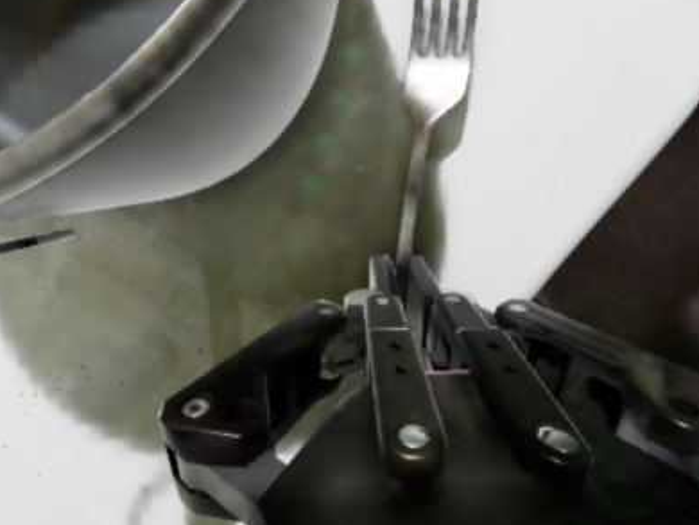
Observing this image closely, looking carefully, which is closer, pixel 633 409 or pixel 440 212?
pixel 633 409

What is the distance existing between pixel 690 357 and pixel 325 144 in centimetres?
149.2

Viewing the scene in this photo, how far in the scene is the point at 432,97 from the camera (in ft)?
0.498

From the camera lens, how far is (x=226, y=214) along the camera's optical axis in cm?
17.2

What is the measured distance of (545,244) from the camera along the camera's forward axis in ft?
0.595

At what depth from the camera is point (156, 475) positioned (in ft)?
0.634

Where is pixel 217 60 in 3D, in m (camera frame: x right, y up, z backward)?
(-0.020, 0.031, -0.060)

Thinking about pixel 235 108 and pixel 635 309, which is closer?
pixel 235 108

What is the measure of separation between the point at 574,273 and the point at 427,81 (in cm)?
116.5

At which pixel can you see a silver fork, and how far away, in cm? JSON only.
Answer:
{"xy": [441, 85], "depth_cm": 15.1}

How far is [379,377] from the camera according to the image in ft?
0.280

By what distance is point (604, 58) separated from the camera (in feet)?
0.548

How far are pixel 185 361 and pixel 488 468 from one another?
15.0 centimetres

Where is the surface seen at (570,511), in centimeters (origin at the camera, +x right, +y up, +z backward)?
(3.6, -4.1, -6.6)

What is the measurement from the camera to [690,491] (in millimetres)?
71

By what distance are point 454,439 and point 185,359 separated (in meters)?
0.143

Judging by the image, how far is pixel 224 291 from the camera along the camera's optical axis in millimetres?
178

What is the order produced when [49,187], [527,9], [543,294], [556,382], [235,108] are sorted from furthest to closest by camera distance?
[543,294]
[527,9]
[556,382]
[235,108]
[49,187]
